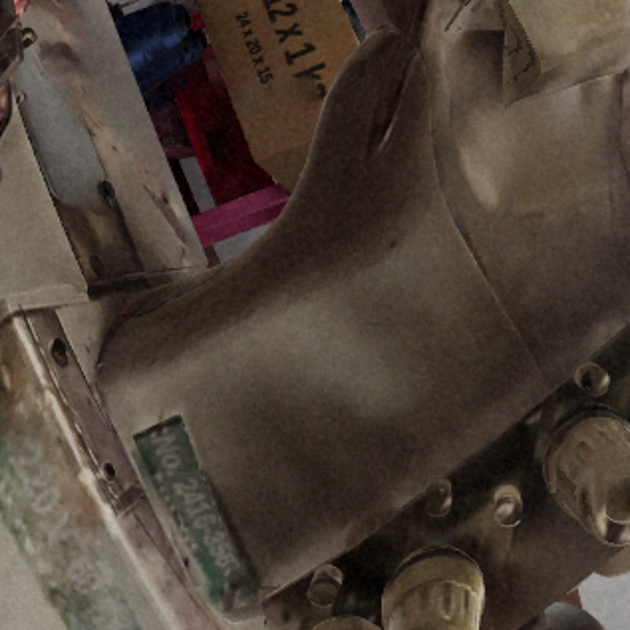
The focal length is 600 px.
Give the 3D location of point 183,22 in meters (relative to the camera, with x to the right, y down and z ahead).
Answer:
(-0.147, -0.333, 0.615)

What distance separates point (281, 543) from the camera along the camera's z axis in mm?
186

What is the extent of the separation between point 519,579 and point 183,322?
0.438 ft

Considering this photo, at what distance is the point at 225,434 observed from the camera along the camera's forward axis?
0.616 feet

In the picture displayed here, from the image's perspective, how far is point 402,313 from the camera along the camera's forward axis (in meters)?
0.171

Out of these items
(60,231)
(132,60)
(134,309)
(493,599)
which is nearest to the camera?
(493,599)

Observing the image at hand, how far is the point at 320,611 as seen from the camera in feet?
0.540

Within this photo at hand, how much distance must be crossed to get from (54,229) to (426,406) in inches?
5.69

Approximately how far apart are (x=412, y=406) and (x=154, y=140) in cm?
24.0

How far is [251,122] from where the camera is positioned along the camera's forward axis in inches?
24.18

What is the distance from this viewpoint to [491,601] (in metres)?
0.153

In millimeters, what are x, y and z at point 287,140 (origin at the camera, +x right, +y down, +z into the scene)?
(-29, -181, 601)

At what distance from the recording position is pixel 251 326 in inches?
7.16

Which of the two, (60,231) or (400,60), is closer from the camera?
(400,60)

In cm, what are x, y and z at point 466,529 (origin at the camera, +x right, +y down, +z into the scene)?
(4.2, 5.8, 15.3)

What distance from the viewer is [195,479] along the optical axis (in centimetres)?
18.8

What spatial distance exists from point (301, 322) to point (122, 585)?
102 mm

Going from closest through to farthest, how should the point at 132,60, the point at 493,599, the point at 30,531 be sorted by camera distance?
1. the point at 493,599
2. the point at 30,531
3. the point at 132,60

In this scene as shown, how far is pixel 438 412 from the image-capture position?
0.172m

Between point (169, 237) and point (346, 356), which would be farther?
point (169, 237)

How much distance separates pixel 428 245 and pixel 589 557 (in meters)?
0.101

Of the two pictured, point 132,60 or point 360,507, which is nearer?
point 360,507

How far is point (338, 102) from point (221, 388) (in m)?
0.095
